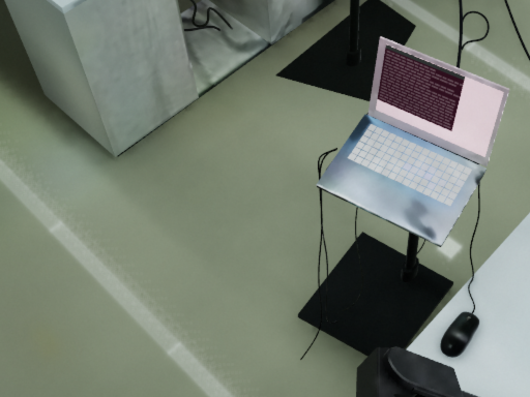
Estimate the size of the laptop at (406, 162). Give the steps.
True size ≈ 37.5 cm
Opposite edges: (382, 219), (450, 64)
Apparent size = √((450 - 382)² + (219 - 64)²) = 169 px
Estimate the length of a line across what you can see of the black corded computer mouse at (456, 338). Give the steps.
True size ≈ 11.7 cm
Opposite edges: (445, 355), (473, 314)
Apparent size = √((473 - 445)² + (355 - 314)²) = 50 px
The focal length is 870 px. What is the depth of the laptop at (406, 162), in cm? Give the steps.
Distance = focal length × true size / apparent size = 870 × 37.5 / 169 = 193.0 cm
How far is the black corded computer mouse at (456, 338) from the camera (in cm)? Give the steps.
Distance = focal length × true size / apparent size = 870 × 11.7 / 50 = 203.6 cm
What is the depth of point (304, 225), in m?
3.025
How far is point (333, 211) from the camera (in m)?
3.062
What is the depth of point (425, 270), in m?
2.898
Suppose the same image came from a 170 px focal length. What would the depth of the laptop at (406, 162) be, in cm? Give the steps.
Distance = focal length × true size / apparent size = 170 × 37.5 / 169 = 37.7 cm
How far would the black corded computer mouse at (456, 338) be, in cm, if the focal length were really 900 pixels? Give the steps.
Distance = focal length × true size / apparent size = 900 × 11.7 / 50 = 210.6 cm
